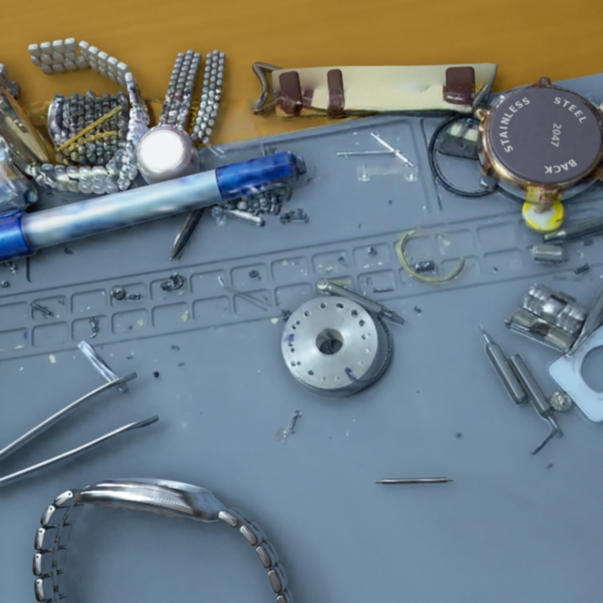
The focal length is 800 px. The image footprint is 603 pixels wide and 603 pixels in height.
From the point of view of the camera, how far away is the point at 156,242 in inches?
11.86

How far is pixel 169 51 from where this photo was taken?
33.0 cm

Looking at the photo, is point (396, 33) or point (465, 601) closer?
point (465, 601)

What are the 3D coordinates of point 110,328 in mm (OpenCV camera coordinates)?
(-69, 10, 292)

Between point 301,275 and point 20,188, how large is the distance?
10.9cm

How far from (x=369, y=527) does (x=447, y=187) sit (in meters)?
0.123

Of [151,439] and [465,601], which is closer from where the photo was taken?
[465,601]

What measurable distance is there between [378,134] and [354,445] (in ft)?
0.387

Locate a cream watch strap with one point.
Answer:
(419, 95)

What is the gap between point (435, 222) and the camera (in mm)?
291

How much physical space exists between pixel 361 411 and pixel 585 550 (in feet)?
0.269

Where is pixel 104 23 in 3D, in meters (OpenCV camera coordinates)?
(-0.083, -0.117, 0.338)

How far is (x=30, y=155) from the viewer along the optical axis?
0.968 ft

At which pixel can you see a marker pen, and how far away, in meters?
(81, 215), 0.290 meters

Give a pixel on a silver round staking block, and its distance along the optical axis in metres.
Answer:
[315, 328], 0.269 metres

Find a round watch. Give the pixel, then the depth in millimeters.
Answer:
(551, 165), 277 millimeters

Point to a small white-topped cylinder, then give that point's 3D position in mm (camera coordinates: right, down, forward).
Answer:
(167,142), at (-49, -58, 295)

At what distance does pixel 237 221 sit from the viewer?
11.82 inches

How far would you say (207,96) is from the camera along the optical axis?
0.314 meters

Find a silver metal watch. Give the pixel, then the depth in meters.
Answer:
[49,560], 0.248 meters

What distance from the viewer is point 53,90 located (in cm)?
33.0

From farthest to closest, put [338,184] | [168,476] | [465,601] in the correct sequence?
[338,184] → [168,476] → [465,601]

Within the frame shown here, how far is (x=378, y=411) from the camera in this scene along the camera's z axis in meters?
0.271
